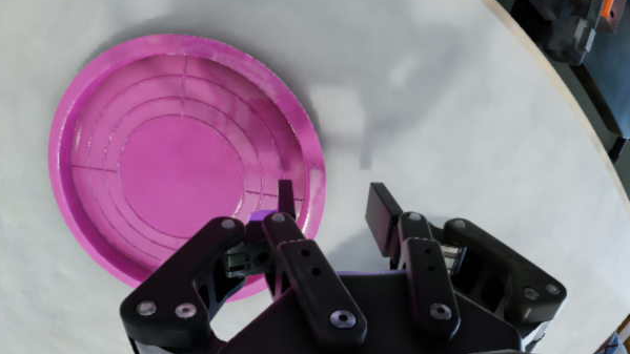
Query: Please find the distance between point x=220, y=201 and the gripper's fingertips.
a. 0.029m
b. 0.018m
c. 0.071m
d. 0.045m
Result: c. 0.071m
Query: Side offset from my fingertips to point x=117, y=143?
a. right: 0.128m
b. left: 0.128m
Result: b. left: 0.128m
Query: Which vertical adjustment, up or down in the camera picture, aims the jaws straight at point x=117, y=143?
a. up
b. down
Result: a. up
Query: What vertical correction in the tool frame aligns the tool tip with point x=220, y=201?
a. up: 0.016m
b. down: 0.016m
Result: b. down: 0.016m
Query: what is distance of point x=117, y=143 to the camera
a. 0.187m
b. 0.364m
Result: a. 0.187m
